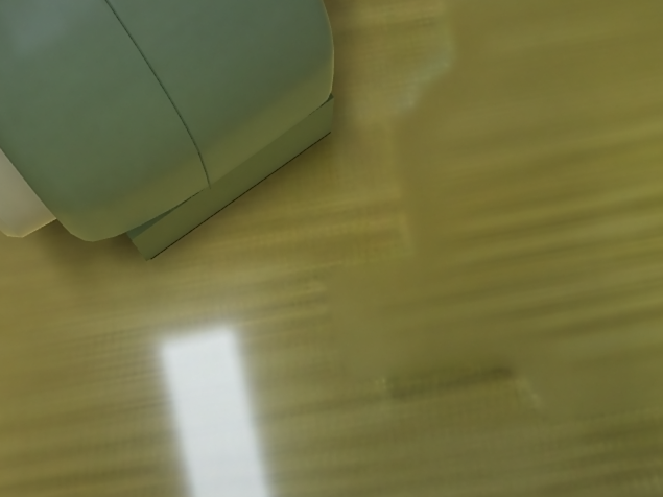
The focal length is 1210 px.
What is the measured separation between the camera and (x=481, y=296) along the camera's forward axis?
0.250 metres

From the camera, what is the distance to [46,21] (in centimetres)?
18.3

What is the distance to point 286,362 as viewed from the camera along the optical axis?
24.7cm

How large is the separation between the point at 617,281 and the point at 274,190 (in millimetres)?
74

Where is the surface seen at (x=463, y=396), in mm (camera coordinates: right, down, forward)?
(27, 30, 245)

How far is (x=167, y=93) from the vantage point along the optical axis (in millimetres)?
192

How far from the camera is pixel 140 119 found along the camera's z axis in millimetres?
193

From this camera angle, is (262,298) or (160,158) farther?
(262,298)

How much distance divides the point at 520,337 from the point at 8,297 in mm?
106

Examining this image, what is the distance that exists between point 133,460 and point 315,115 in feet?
0.257

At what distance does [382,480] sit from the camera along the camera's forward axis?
0.793 feet

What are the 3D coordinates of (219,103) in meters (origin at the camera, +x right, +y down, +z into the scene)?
(-0.018, -0.024, 0.199)

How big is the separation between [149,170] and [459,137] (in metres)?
0.081

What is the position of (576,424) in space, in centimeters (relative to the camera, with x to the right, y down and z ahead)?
(4.9, 3.5, 24.4)

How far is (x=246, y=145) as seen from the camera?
221 millimetres

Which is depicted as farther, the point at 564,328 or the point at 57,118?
the point at 564,328

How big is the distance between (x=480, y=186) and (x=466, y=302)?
0.025 metres

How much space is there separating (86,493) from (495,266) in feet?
0.313

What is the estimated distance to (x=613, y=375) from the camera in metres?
0.246

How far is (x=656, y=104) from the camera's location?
0.851 feet

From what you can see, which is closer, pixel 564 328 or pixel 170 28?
pixel 170 28
